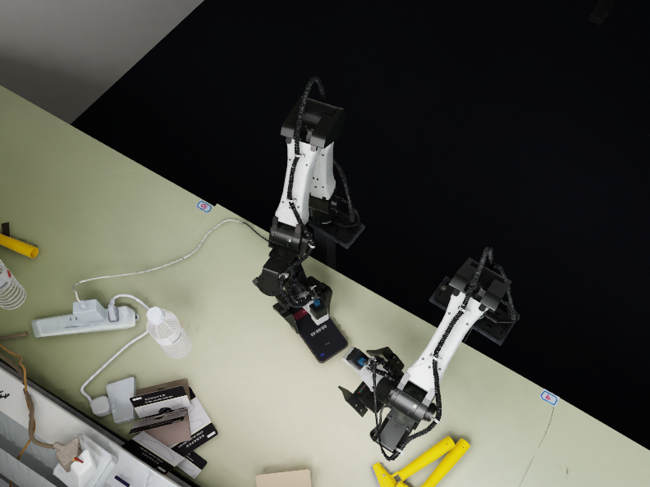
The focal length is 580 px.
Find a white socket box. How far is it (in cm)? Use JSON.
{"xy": [101, 460], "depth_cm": 108.9}
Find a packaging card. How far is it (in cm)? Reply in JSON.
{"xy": [205, 433], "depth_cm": 129.6}
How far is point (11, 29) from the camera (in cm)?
207.5
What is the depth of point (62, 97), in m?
2.42
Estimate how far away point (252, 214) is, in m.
2.40
